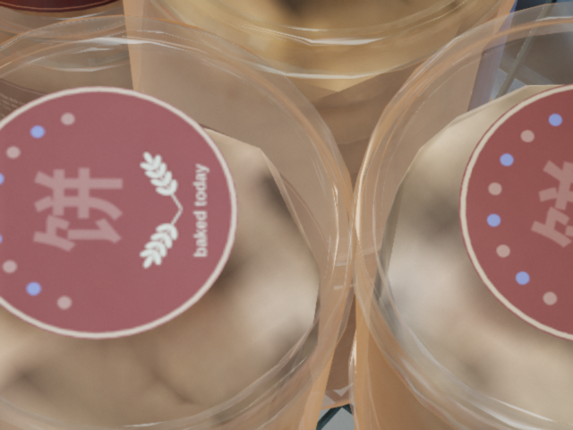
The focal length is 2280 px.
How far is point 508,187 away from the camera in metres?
0.544

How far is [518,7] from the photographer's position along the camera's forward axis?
0.966 metres

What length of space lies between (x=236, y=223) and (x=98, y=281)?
0.036m

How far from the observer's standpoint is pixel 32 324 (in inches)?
20.81

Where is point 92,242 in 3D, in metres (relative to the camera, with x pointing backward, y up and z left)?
(-0.539, -0.006, 0.046)

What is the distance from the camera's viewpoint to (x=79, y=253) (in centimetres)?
53.7

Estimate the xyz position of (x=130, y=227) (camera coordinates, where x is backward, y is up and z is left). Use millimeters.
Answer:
(-541, -3, 37)

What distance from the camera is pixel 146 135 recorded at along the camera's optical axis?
21.73 inches

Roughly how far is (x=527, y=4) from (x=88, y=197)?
44.9 cm

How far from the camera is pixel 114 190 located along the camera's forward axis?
545 mm

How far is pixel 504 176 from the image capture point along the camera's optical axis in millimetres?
545

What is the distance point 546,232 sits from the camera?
53.9cm

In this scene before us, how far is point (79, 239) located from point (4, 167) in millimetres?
26

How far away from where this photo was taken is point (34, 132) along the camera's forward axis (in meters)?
0.550

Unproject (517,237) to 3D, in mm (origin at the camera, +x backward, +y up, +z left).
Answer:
(-539, -5, -54)

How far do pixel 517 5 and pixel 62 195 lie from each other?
457mm

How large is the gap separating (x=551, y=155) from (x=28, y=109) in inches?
4.98

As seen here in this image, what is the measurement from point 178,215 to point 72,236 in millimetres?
26
